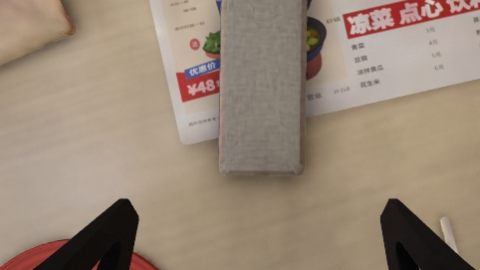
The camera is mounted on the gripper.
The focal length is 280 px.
left/right distance from the fingertips to the grey glasses case at (279, 64)
[millimetres] Positive means right.
+11
How far does the hand have to reach forward to get level with the grey glasses case at (279, 64) (millimetres)?
110
Which way is the surface at (124, 177) from the fingertips, left or right, and how far (millimetres)? Use signs: + is right.
-107
Robot, how far forward along the gripper's axis is the surface at (124, 177) from your fingertips (millimetres)?
75
